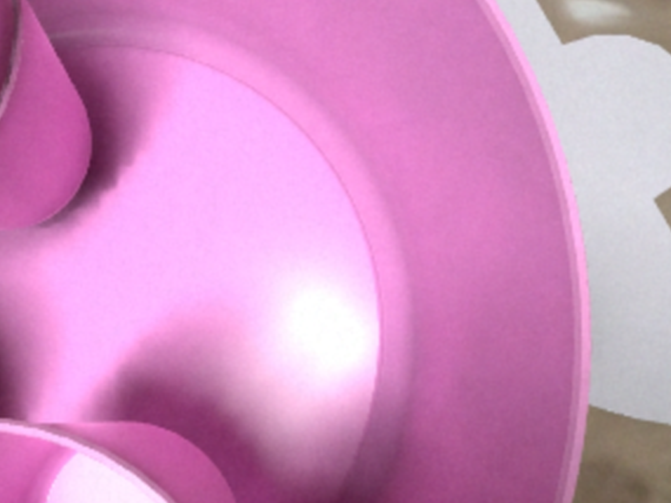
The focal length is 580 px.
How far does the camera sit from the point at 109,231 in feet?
0.604

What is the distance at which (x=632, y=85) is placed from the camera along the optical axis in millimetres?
198

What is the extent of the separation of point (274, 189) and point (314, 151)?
0.017 meters

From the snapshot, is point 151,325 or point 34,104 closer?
point 34,104

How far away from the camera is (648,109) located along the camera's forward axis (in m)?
0.196

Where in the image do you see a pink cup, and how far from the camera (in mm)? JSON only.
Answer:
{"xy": [43, 125], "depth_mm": 140}

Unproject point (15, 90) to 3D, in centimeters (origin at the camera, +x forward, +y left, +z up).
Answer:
(12.1, 7.0, 3.5)

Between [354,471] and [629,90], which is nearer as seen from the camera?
[354,471]

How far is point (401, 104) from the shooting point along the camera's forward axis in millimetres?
157

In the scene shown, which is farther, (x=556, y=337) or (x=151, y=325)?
(x=151, y=325)

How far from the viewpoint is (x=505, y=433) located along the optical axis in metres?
0.124

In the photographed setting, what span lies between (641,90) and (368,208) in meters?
0.087

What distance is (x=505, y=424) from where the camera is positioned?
12.5 cm

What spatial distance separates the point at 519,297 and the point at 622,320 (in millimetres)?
75

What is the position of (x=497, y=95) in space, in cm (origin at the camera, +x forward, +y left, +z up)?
(12.4, -3.0, 2.9)

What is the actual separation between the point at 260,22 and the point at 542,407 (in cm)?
13.2

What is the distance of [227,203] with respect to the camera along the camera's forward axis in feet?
0.612

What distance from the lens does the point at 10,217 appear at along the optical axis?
15.8 centimetres
